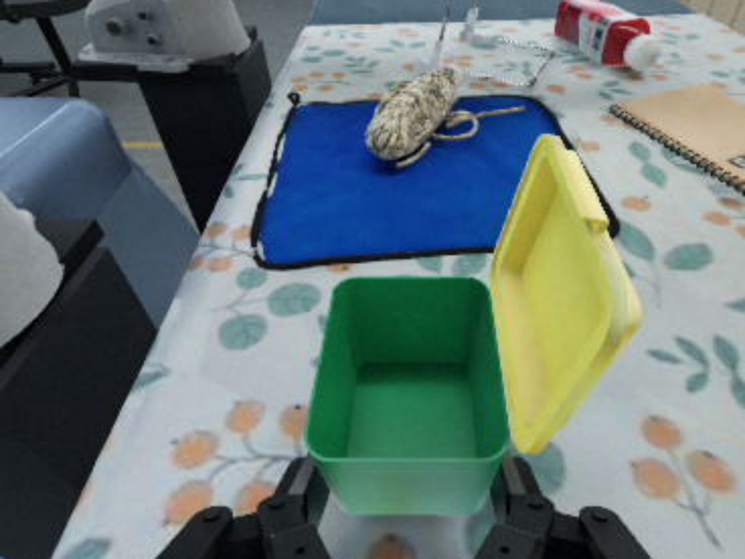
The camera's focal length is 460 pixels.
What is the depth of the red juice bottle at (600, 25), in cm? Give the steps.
Actual size ~ 7.6 cm
Edge pixels: (588, 56), (610, 4)
Size in pixels = sqrt((610 - 588)**2 + (56 - 4)**2) = 56 px
Distance = focal length * actual size / size in pixels = 460 * 7.6 / 56 = 62.4 cm
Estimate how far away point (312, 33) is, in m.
0.755
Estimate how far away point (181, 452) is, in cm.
24.0
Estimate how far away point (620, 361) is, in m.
0.282
